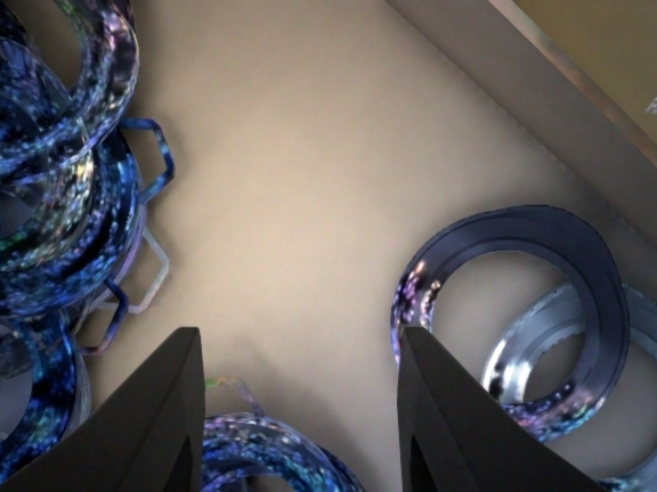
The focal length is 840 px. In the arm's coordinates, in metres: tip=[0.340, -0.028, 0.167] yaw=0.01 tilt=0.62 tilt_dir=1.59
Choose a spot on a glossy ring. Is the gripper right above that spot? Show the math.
Glossy ring: at (581, 263)
Where the gripper would land: (305, 310)
Offset right in the image ≈ 0.083 m
Offset up in the image ≈ 0.015 m
Image right, in the arm's axes = (cos(yaw), sin(yaw)) = (cos(0.01), sin(0.01)) = (1.000, 0.010)
Image up, in the arm's axes = (-sin(yaw), cos(yaw)) = (-0.010, 1.000)
Move = offset right · image right + offset up · image up = 0.083 · (1.000, 0.010) + 0.015 · (-0.010, 1.000) = (0.083, 0.016) m
New position = tip + move = (0.340, -0.028) + (0.083, 0.016) = (0.423, -0.012) m
Length of the move = √(0.083² + 0.016²) = 0.085 m
Lined up (within 0.02 m)? 0.085 ≥ 0.02, so no
